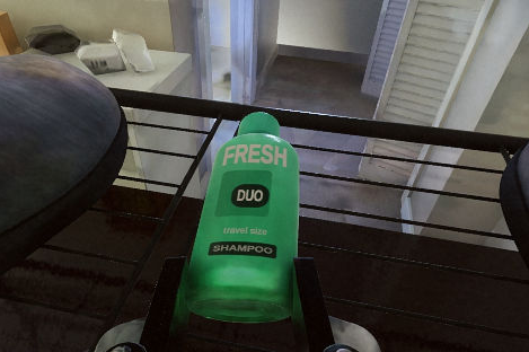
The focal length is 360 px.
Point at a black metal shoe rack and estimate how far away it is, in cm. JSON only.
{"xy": [196, 106], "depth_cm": 28.4}
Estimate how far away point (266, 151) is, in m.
0.15
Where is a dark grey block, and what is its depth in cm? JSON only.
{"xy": [53, 38], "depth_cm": 98.3}
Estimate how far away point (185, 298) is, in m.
0.12
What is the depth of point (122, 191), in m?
0.43
